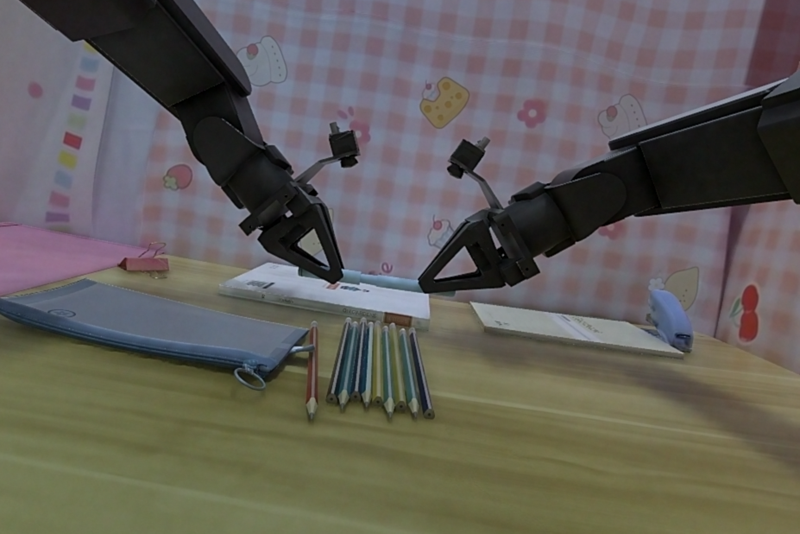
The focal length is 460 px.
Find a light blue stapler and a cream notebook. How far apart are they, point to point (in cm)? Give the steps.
Light blue stapler: pixel (664, 301), depth: about 55.7 cm
Cream notebook: pixel (519, 320), depth: about 57.2 cm
Difference across the image: about 17.1 cm
Depth difference = 57.2 - 55.7 = 1.5 cm
Distance = sqrt(difference across the image^2 + depth difference^2) = sqrt(17.1^2 + 1.5^2) = 17.2 cm
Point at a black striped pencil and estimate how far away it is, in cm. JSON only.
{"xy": [343, 347], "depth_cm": 38.0}
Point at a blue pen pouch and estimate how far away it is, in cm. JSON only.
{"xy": [133, 320], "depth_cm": 36.6}
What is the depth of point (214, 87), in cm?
44.3
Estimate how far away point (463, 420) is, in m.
0.295
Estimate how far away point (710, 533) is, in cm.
21.2
